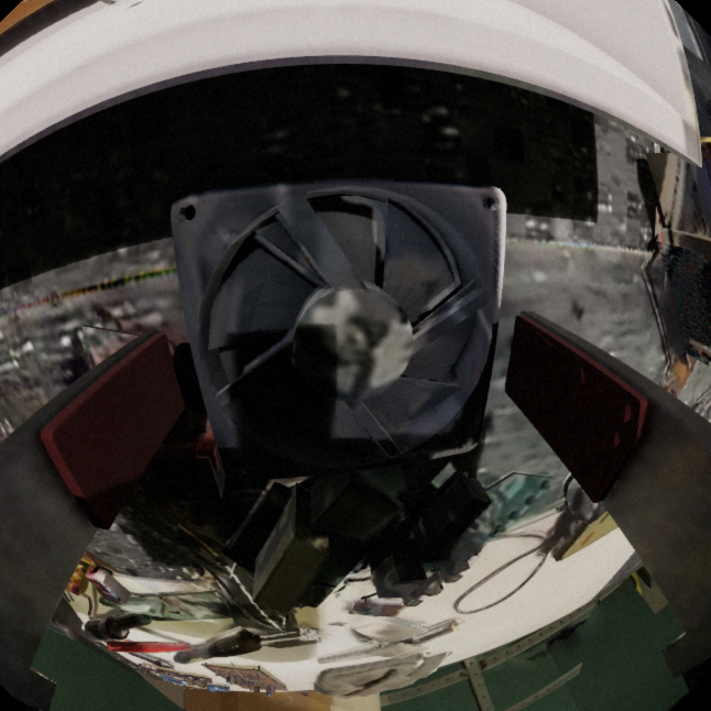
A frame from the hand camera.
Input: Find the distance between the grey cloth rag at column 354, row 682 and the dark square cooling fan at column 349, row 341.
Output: 407 millimeters
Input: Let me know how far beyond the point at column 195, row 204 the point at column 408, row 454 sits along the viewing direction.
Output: 37 millimeters
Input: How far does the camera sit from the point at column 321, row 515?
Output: 99 millimeters
